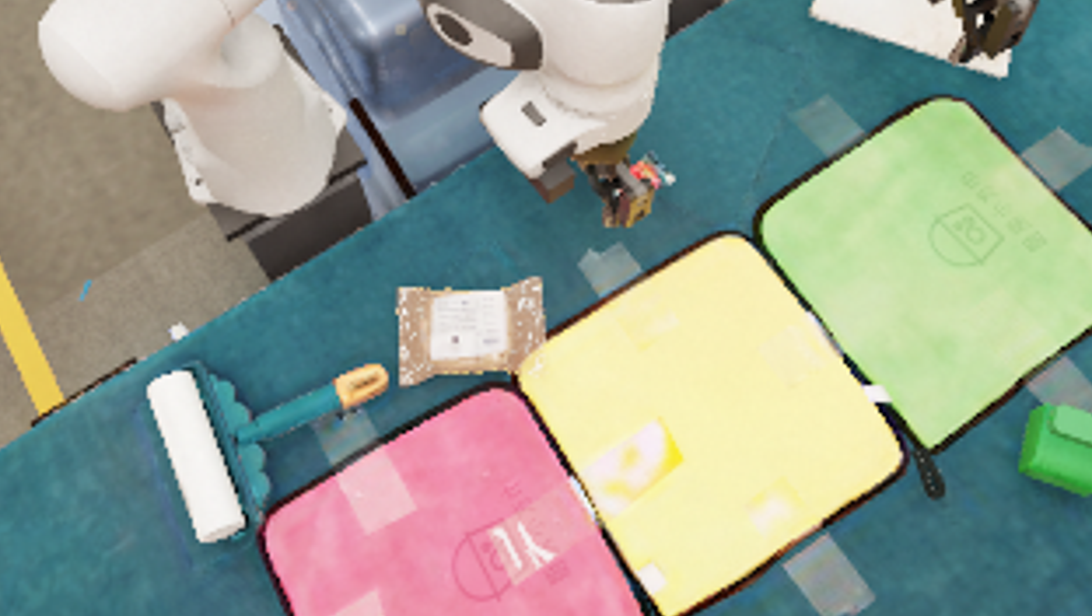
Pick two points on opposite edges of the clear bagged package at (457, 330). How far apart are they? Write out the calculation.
True size: about 14.6 cm
Endpoints: (399, 334), (545, 326)
Size in pixels = sqrt((545 - 399)^2 + (334 - 326)^2) = 146 px
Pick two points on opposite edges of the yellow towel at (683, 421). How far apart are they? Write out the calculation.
True size: about 29.6 cm
Endpoints: (589, 304), (787, 550)
Size in pixels = sqrt((787 - 589)^2 + (550 - 304)^2) = 316 px
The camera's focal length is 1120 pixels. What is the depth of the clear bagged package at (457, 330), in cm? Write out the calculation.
Distance from the camera = focal length * true size / size in pixels = 1120 * 14.6 / 146 = 112.0 cm
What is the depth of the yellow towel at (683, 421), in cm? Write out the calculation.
Distance from the camera = focal length * true size / size in pixels = 1120 * 29.6 / 316 = 104.9 cm
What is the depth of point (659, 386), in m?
1.10
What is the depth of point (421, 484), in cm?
107.1
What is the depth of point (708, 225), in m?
1.17
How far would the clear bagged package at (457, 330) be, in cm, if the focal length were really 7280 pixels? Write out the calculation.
Distance from the camera = focal length * true size / size in pixels = 7280 * 14.6 / 146 = 728.0 cm
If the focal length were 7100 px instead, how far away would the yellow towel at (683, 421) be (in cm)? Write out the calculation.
Distance from the camera = focal length * true size / size in pixels = 7100 * 29.6 / 316 = 665.1 cm
